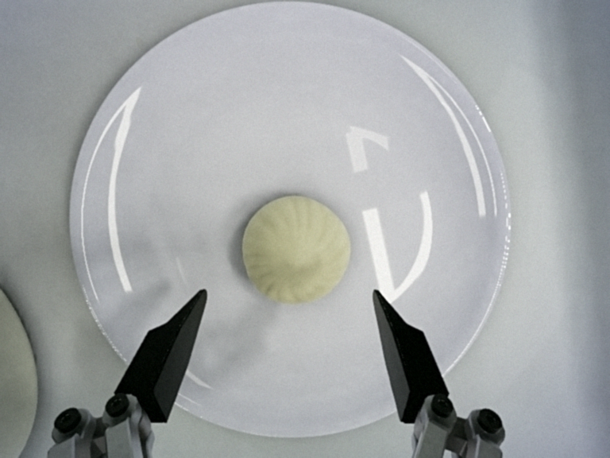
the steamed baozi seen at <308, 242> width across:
7.4 cm
